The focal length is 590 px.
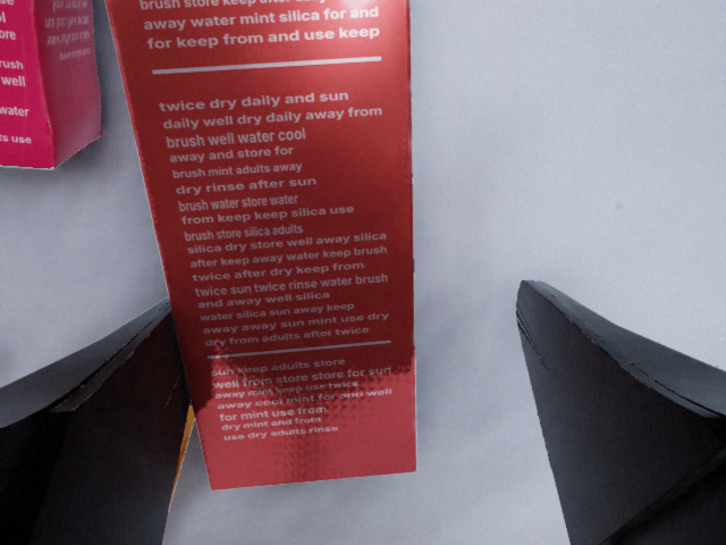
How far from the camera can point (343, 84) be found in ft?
0.359

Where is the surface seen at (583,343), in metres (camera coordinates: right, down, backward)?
(0.040, 0.013, -0.106)

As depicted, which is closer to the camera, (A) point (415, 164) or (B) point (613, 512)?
(B) point (613, 512)

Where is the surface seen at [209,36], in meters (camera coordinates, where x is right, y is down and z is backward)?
(-0.027, -0.042, -0.104)

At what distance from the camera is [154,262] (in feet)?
0.533

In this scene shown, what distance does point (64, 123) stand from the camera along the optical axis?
0.396ft

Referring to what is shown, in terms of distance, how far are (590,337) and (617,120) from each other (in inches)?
3.06

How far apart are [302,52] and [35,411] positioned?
0.239 feet

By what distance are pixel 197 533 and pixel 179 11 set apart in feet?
0.574

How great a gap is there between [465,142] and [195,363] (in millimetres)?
88

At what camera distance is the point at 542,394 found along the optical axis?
0.437ft

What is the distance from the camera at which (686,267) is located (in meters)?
0.175

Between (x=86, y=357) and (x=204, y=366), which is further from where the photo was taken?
(x=204, y=366)

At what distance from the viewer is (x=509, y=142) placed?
15.5 cm

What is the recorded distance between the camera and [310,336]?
132mm

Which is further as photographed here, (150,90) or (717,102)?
(717,102)

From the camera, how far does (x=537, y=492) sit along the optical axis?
21.1 cm
